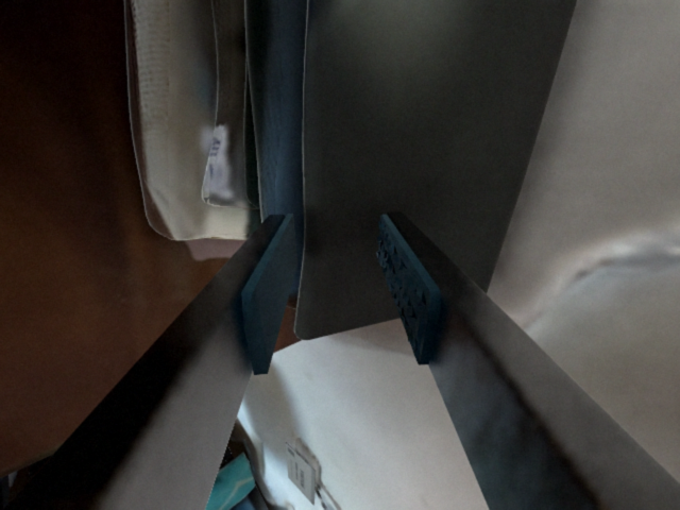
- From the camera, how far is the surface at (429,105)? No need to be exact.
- roughly 11 centimetres
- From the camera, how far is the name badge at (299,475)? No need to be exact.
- roughly 49 centimetres
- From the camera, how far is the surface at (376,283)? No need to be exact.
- roughly 13 centimetres
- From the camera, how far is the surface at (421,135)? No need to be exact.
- roughly 11 centimetres
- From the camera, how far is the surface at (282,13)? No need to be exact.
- roughly 10 centimetres
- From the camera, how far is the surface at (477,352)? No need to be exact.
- roughly 4 centimetres
